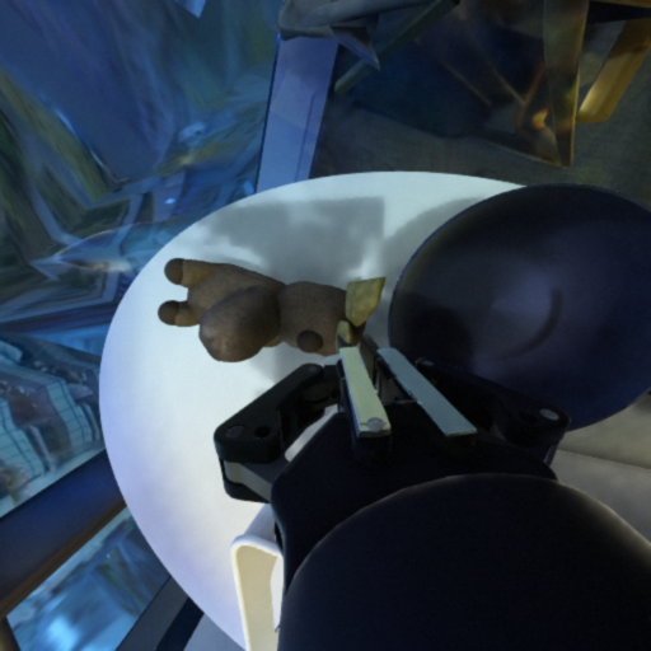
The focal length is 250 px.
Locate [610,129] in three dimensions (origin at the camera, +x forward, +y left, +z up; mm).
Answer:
(670, -779, 536)

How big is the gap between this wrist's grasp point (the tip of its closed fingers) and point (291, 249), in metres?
0.149

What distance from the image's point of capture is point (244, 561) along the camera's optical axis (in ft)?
0.566

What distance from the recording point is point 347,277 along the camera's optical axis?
0.259m

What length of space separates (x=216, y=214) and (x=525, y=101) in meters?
0.967

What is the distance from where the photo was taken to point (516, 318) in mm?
219

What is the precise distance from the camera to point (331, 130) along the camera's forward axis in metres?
0.878

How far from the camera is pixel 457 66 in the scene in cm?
73.1

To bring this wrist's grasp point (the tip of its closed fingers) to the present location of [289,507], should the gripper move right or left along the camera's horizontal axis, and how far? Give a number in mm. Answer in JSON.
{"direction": "left", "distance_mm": 30}

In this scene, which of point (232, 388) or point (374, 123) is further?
point (374, 123)

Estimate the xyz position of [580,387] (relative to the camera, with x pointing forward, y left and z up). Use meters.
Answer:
(0.189, -0.196, -0.047)

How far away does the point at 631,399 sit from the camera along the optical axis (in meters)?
0.162

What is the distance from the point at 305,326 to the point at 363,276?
9.9 centimetres

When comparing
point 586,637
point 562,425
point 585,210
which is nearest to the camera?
point 586,637

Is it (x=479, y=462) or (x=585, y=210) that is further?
(x=585, y=210)

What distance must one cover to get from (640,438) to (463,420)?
0.941 feet

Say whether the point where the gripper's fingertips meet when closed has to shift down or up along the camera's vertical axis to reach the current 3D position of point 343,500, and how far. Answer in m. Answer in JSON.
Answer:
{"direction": "down", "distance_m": 0.029}

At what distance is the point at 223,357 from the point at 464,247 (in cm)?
21.2

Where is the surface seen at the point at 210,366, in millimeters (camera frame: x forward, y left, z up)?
(355, 167, -60)

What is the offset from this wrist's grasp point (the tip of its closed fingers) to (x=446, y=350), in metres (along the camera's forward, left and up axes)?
(0.066, -0.099, -0.008)

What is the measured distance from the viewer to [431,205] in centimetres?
21.9

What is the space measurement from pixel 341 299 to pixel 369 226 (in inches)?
3.71

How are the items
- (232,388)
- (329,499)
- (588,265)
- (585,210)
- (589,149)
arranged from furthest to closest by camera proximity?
(589,149), (232,388), (588,265), (585,210), (329,499)

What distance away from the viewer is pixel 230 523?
0.447 meters

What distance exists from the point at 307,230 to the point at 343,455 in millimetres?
230

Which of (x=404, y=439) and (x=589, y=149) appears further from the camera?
(x=589, y=149)

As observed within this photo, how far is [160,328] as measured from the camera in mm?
365
